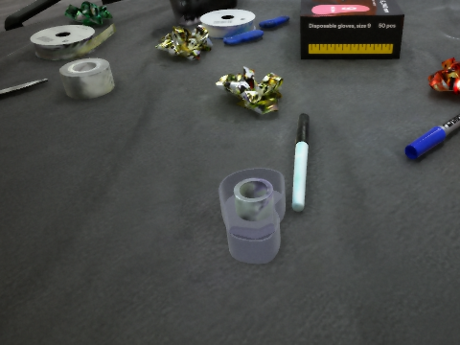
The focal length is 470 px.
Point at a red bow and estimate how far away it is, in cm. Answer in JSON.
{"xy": [458, 74], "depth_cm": 52.9}
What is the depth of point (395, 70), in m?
0.58
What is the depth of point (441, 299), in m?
0.29
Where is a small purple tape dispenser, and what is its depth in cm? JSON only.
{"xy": [259, 207], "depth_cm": 34.1}
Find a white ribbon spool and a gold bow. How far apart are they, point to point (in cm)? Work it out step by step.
White ribbon spool: pixel (56, 45), depth ≈ 60.6 cm
Gold bow: pixel (175, 42), depth ≈ 63.5 cm
Gap in the image plane ≈ 14.8 cm
Depth gap = 63.5 - 60.6 = 2.9 cm
Total distance = sqrt(gap in the image plane^2 + depth gap^2) = sqrt(14.8^2 + 2.9^2) = 15.1 cm
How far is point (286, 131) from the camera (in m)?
0.46
